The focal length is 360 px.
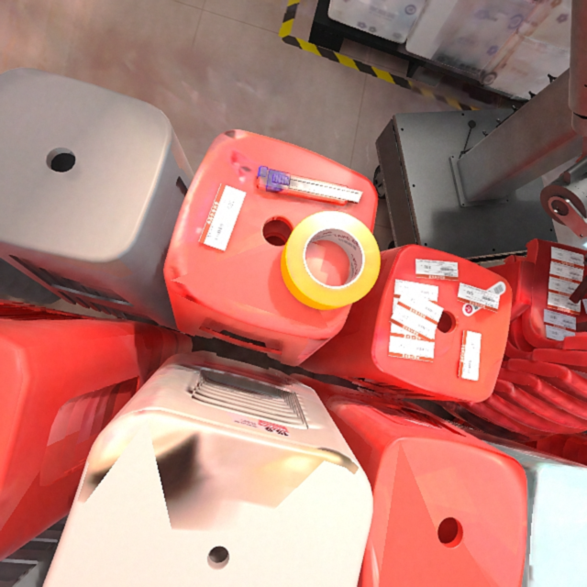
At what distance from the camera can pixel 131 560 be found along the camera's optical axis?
0.349 m

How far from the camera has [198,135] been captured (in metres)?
1.530

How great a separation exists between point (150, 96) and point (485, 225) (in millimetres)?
1425

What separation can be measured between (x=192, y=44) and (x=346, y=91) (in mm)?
719

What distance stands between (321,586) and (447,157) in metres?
1.248

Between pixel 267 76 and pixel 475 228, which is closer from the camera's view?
pixel 475 228

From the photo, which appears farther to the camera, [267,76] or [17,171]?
[267,76]

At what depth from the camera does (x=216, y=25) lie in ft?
5.314

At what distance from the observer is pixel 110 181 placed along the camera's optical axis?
0.537 m

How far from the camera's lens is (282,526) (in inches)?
14.74

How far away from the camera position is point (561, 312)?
0.861 m

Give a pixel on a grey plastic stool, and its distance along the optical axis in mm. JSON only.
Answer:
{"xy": [133, 195], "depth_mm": 538}

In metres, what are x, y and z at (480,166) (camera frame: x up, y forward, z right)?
(0.393, 1.108, 0.577)

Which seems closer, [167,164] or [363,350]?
[167,164]

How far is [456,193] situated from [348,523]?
1119mm

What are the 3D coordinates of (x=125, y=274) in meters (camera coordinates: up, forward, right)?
(0.030, 0.578, -0.271)

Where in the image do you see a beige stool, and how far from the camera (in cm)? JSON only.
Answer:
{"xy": [249, 471], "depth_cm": 37.7}

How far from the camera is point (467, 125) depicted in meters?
1.255

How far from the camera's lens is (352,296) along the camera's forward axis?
475 millimetres
